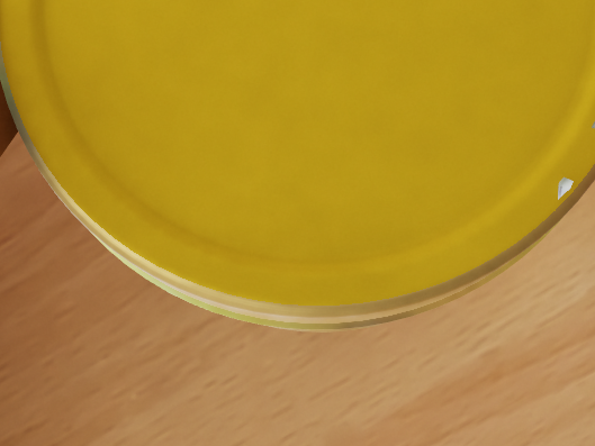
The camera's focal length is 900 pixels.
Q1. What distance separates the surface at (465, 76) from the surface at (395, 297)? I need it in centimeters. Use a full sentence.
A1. The 3D distance between the surface at (465, 76) and the surface at (395, 297) comes to 2.2 centimeters.

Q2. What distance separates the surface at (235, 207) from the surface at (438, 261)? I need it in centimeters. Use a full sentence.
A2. The 3D distance between the surface at (235, 207) and the surface at (438, 261) comes to 1.9 centimeters.

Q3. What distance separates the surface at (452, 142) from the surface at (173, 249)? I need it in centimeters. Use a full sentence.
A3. The 3D distance between the surface at (452, 142) and the surface at (173, 249) comes to 2.8 centimeters.

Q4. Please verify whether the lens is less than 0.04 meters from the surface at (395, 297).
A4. no

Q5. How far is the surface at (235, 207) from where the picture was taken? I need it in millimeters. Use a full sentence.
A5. The z-distance from the camera to the surface at (235, 207) is 84 millimeters.

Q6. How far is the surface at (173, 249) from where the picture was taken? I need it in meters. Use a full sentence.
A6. The estimated depth of the surface at (173, 249) from the camera is 0.083 meters.

